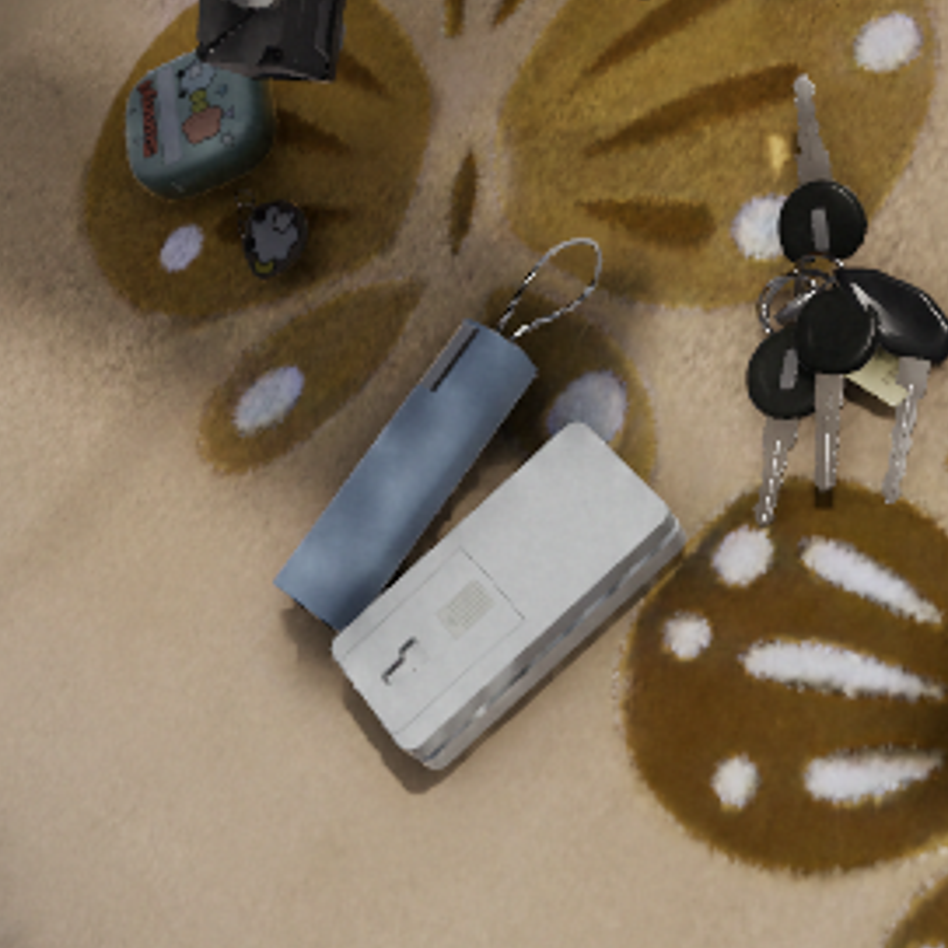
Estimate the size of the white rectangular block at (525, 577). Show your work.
Physical span ≈ 10.8 cm
Edge pixels: (378, 713), (636, 476)
Apparent span = √((636 - 378)² + (713 - 476)²) = 350 px
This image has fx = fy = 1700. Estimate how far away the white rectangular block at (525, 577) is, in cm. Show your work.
Distance = focal length · physical span / apparent span = 1700 · 10.8 / 350 = 52.5 cm
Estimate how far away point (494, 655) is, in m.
0.515
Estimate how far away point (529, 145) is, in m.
0.625
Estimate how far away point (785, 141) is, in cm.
58.4
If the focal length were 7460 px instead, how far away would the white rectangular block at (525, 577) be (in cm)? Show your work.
Distance = focal length · physical span / apparent span = 7460 · 10.8 / 350 = 230.2 cm
